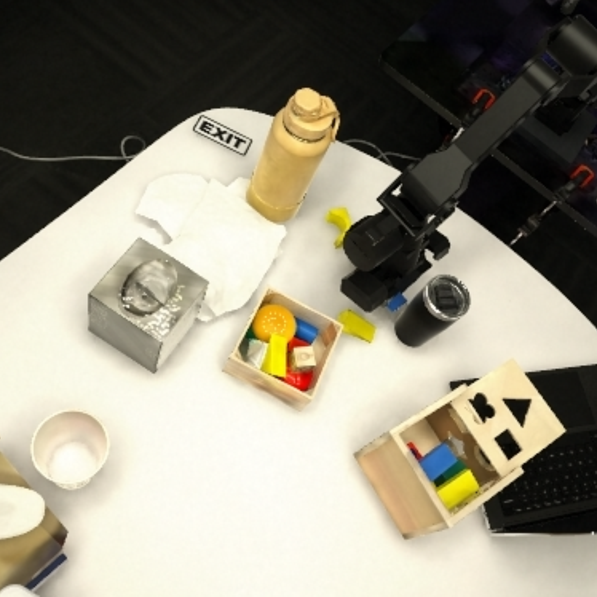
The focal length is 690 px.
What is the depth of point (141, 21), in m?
2.172
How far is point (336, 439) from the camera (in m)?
1.017
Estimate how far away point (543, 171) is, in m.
1.184
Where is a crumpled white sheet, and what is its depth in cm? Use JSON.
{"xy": [224, 227], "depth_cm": 107.4}
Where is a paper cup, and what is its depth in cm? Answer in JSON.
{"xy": [66, 462], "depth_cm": 89.2}
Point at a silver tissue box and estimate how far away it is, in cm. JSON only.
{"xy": [115, 316], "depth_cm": 88.1}
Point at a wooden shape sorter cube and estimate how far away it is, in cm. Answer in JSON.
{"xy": [406, 482], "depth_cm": 90.8}
